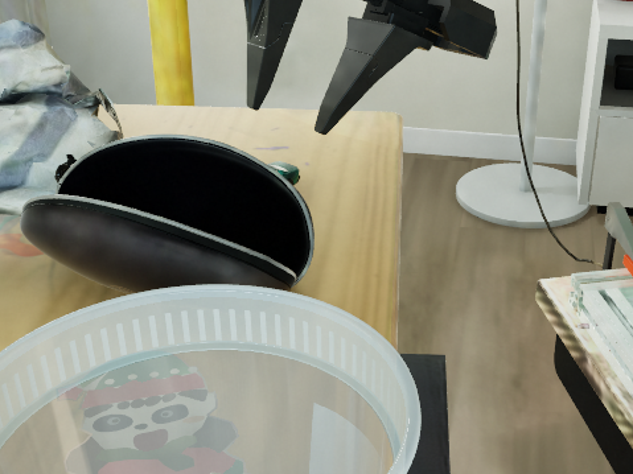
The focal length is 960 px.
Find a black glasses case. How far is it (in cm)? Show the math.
Location: (156, 227)
Edges: (21, 216), (308, 211)
Apparent size = √((308 − 21)² + (216 − 211)²) = 287 px
Physical size ≈ 15.5 cm
Depth = focal length × physical size / apparent size = 960 × 15.5 / 287 = 51.8 cm
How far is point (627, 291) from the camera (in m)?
1.00
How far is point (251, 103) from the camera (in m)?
0.52
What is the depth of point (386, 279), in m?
0.57
